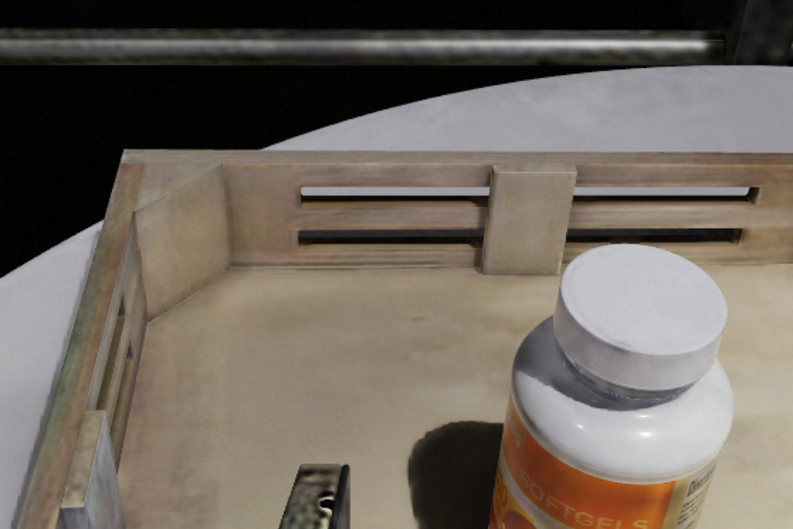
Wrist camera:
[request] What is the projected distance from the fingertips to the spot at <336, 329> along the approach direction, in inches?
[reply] 7.9 in
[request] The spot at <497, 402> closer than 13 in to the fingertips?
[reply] Yes
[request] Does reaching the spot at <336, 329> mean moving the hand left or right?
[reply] Left
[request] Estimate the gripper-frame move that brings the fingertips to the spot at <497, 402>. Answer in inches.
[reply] 0.4 in to the left / 2.1 in down / 6.8 in forward
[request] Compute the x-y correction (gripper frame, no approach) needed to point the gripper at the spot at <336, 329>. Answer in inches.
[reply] 2.6 in to the left / 1.4 in down
